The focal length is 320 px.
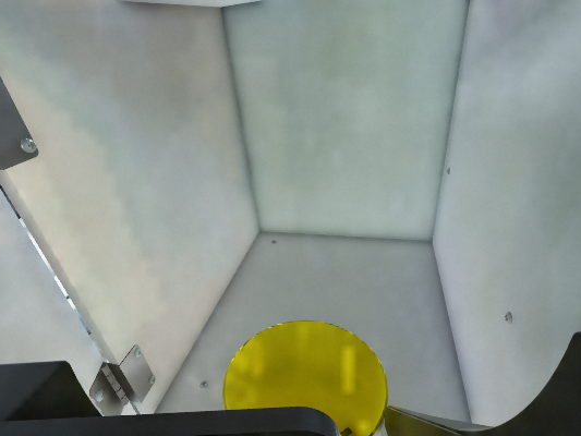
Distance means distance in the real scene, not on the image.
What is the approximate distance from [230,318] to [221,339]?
0.086 ft

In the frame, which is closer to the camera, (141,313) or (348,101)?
(141,313)

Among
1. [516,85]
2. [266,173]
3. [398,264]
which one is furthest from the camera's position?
[266,173]

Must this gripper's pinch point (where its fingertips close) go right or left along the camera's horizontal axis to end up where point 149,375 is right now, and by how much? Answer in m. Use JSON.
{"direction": "left", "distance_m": 0.117}

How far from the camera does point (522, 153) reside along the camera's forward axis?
0.171 m

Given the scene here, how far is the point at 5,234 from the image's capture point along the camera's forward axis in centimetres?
15.3

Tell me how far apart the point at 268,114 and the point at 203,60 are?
0.327ft

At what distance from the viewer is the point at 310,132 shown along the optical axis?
1.249ft

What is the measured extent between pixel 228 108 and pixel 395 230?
10.17 inches

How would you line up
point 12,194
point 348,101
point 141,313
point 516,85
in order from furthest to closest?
1. point 348,101
2. point 141,313
3. point 516,85
4. point 12,194

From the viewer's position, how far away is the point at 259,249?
437mm

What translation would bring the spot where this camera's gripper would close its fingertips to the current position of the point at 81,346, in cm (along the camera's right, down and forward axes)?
(-14.0, -0.7, 5.8)

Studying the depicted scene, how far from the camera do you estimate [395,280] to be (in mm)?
361

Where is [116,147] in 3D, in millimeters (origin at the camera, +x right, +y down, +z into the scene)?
(-115, -46, 206)

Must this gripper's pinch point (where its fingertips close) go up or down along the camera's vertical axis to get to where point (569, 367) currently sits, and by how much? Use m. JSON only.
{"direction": "up", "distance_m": 0.066}

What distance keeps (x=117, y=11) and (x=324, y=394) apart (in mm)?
278

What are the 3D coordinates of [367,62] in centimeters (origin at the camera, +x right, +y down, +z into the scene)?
(7.9, -15.9, 32.9)

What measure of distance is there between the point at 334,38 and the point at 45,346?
0.345 meters

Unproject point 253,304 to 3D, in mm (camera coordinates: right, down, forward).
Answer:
(-41, 95, 348)

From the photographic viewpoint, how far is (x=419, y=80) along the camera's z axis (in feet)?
1.073

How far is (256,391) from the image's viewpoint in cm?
18.5

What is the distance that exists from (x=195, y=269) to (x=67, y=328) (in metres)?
0.128

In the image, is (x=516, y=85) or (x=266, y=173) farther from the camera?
(x=266, y=173)

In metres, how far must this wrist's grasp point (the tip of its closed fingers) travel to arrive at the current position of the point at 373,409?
0.046

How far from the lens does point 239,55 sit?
354mm

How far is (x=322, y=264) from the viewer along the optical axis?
1.302 feet

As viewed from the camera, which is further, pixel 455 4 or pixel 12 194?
pixel 455 4
